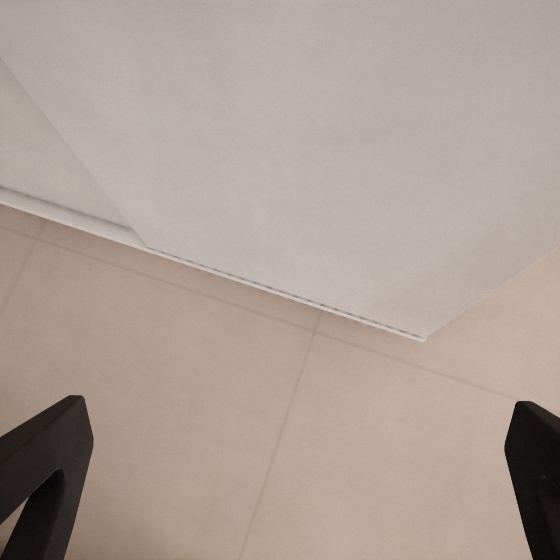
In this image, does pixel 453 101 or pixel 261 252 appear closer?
pixel 453 101

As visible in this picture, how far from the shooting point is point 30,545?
3.78 inches

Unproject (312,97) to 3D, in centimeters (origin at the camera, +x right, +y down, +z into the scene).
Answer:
(1.7, -9.5, 28.1)

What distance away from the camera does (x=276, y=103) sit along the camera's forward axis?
29.7 cm

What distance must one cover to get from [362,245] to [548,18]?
0.273m

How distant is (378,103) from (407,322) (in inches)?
16.13

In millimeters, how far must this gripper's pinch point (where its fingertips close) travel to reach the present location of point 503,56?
175

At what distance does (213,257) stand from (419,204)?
0.353m

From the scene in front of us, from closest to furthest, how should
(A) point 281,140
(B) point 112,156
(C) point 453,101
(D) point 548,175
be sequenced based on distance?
(C) point 453,101 < (D) point 548,175 < (A) point 281,140 < (B) point 112,156

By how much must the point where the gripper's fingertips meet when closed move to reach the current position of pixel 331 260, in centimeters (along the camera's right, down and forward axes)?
(4.5, -4.9, 40.3)

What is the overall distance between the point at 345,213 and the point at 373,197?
0.042 metres

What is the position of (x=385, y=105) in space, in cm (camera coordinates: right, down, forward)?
(5.2, -8.6, 26.6)

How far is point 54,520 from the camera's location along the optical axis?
0.099 metres

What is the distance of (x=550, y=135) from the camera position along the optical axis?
24.7 centimetres

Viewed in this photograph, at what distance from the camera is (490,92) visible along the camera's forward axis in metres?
0.234

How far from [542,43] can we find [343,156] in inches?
5.49

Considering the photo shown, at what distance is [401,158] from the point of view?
12.10 inches

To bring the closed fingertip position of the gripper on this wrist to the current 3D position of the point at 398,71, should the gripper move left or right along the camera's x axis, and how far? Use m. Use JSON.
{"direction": "right", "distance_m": 0.049}

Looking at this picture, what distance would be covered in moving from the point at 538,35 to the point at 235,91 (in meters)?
0.157

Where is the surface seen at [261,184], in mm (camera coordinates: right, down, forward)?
(-14, -72, 405)

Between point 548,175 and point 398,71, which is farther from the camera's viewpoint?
point 548,175

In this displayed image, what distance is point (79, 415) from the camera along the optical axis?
110mm

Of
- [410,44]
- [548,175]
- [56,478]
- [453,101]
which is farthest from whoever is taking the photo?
[548,175]

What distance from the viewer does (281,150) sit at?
346 mm

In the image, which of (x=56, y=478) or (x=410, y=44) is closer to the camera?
(x=56, y=478)

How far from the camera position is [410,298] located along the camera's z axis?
547mm

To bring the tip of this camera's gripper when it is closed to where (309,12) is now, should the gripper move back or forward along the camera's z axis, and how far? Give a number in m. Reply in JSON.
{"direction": "forward", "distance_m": 0.110}
